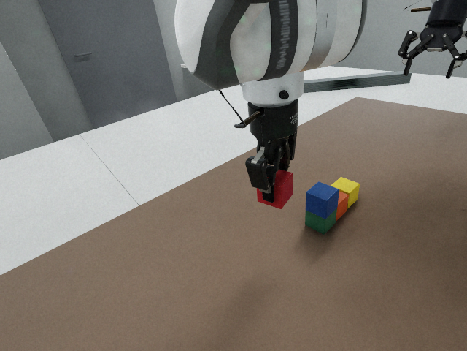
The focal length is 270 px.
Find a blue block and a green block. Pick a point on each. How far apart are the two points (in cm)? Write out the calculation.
Blue block: at (322, 194), depth: about 54.2 cm
Green block: at (321, 223), depth: about 57.1 cm
Offset across the image: about 6.4 cm
Depth offset = 57.1 - 54.2 = 2.9 cm
Straight-line distance = sqrt(offset across the image^2 + depth offset^2) = sqrt(6.4^2 + 2.9^2) = 7.0 cm
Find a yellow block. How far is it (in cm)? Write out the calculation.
Position in the image: (346, 187)
Edges: (340, 177), (356, 200)
Size in the image = sqrt((356 - 340)^2 + (200 - 177)^2) = 28 px
Real size: about 6.6 cm
Depth = focal length * real size / size in the image = 270 * 6.6 / 28 = 63.6 cm
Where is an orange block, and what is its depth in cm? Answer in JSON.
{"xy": [339, 213], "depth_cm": 60.9}
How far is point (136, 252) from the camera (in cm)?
60.5
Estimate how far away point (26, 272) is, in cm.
59.5
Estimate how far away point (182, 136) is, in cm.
114.3
